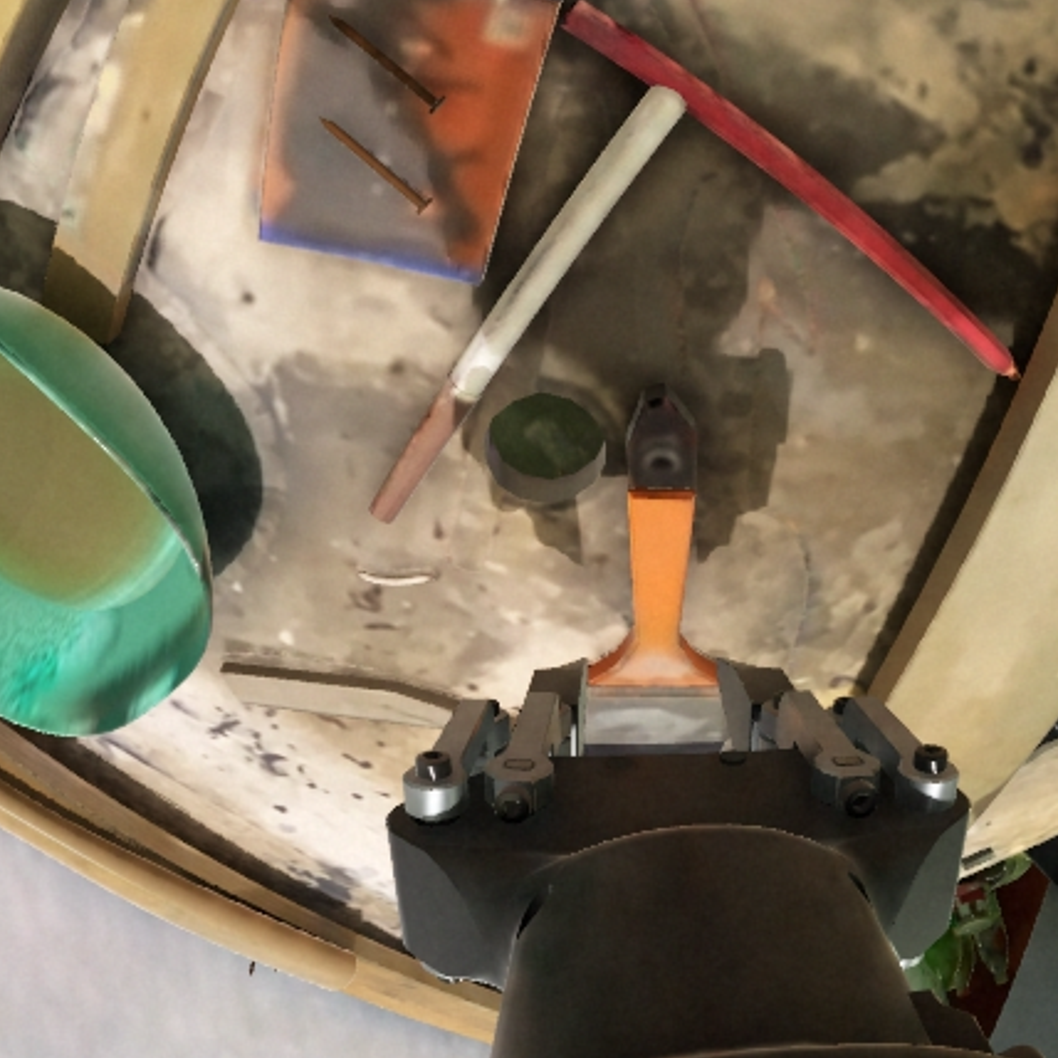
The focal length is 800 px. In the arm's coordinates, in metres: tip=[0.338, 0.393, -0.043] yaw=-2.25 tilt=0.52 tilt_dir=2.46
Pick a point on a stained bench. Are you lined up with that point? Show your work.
Stained bench: at (493, 458)
Where the gripper would land: (649, 582)
Error right in the image ~ -0.051 m
Error up in the image ~ 0.035 m
Image right, in the arm's axes = (cos(yaw), sin(yaw)) = (cos(-2.25), sin(-2.25)) = (-0.628, -0.778)
Image up, in the arm's axes = (-sin(yaw), cos(yaw)) = (0.778, -0.628)
Move = error right * image right + error up * image up = -0.051 * (-0.628, -0.778) + 0.035 * (0.778, -0.628) = (0.059, 0.018) m
New position = tip + move = (0.338, 0.393) + (0.059, 0.018) = (0.397, 0.411) m
Distance to move = sqrt(0.059**2 + 0.018**2) = 0.062 m
Lined up (within 0.02 m)? 0.062 >= 0.02, so no
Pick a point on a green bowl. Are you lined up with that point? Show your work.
Green bowl: at (50, 577)
Where the gripper would land: (649, 582)
Error right in the image ~ -0.224 m
Error up in the image ~ 0.005 m
Image right, in the arm's axes = (cos(yaw), sin(yaw)) = (cos(-2.25), sin(-2.25)) = (-0.628, -0.778)
Image up, in the arm's axes = (-sin(yaw), cos(yaw)) = (0.778, -0.628)
Move = error right * image right + error up * image up = -0.224 * (-0.628, -0.778) + 0.005 * (0.778, -0.628) = (0.145, 0.171) m
New position = tip + move = (0.338, 0.393) + (0.145, 0.171) = (0.483, 0.564) m
Distance to move = sqrt(0.145**2 + 0.171**2) = 0.224 m
Lined up (within 0.02 m)? 0.224 >= 0.02, so no
